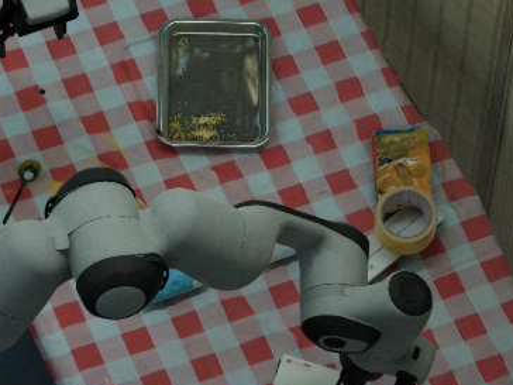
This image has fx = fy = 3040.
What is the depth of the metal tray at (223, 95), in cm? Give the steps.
Physical size: about 18.3 cm
Opposite edges: (156, 83), (272, 83)
Apparent size = 272 - 156 = 116 px
Depth = focal length * physical size / apparent size = 3040 * 18.3 / 116 = 479.6 cm
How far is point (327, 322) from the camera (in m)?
4.19
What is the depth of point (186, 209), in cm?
397.6
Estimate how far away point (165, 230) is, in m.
3.98
